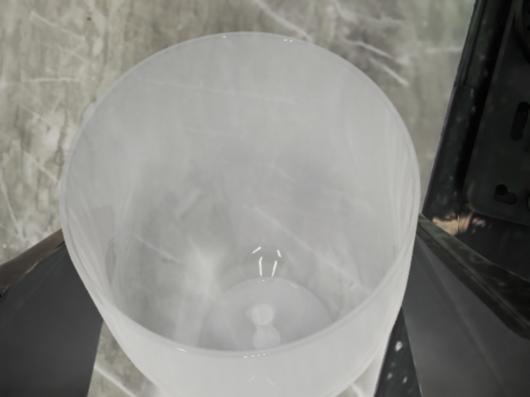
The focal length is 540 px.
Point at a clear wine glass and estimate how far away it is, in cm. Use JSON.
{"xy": [186, 181], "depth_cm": 16.3}
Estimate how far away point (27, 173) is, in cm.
30.6
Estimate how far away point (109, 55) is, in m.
0.299
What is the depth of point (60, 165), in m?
0.304
